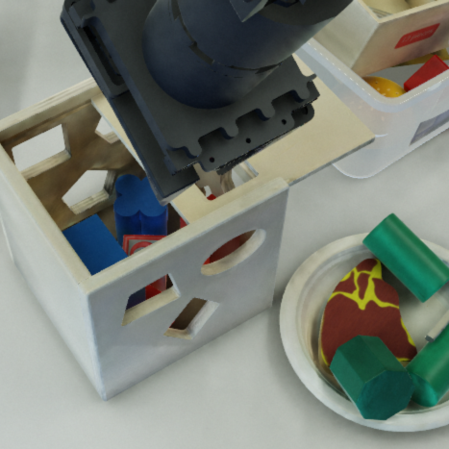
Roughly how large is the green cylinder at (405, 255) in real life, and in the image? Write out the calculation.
True size ≈ 6.0 cm
Edges: (376, 226), (439, 289)
Size in pixels = sqrt((439 - 376)^2 + (289 - 226)^2) = 89 px
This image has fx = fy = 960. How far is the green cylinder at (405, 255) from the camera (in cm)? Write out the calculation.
Distance from the camera = focal length * true size / size in pixels = 960 * 6.0 / 89 = 64.7 cm
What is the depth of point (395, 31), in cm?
69.5
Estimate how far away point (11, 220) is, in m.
0.620
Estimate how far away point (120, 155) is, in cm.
67.0
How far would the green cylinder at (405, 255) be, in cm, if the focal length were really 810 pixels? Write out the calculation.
Distance from the camera = focal length * true size / size in pixels = 810 * 6.0 / 89 = 54.6 cm
